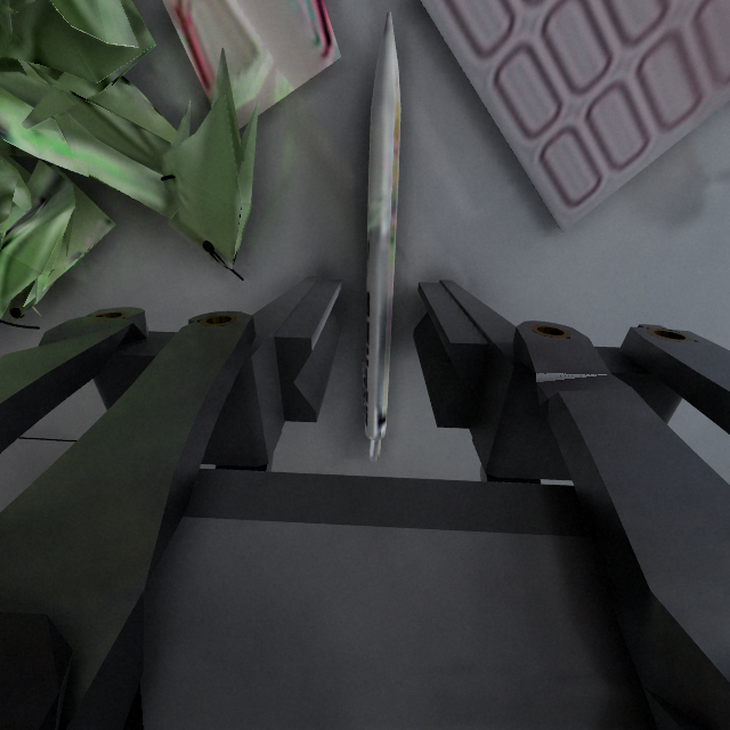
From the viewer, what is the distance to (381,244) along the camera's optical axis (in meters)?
0.099

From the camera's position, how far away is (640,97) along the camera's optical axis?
0.281 ft

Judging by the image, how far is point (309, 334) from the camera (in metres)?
0.063

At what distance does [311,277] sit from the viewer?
108mm

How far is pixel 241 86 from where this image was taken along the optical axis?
0.088 metres

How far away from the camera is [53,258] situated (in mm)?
100

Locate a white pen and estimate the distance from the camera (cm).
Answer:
(383, 145), 8.7 cm

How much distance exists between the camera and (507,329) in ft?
0.216

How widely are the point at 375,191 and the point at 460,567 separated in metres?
0.097

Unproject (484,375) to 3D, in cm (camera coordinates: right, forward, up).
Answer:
(2.4, 6.3, -0.2)

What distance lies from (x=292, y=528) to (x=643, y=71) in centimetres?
13.6

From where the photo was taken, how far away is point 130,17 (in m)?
0.074

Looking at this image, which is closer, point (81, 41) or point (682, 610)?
point (682, 610)

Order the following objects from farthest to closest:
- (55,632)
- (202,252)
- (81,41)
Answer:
1. (202,252)
2. (81,41)
3. (55,632)

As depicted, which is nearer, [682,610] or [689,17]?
[682,610]

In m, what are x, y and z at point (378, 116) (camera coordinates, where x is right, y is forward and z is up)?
(0.004, 0.085, 0.068)

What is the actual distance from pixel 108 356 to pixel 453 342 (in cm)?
5.7
